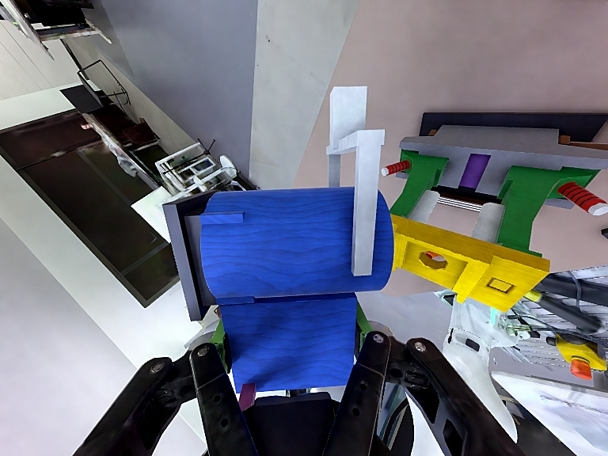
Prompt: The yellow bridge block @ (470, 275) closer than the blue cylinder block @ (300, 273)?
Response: No.

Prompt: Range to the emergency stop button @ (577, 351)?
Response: About 570mm.

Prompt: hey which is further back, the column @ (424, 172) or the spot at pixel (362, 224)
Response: The column @ (424, 172).

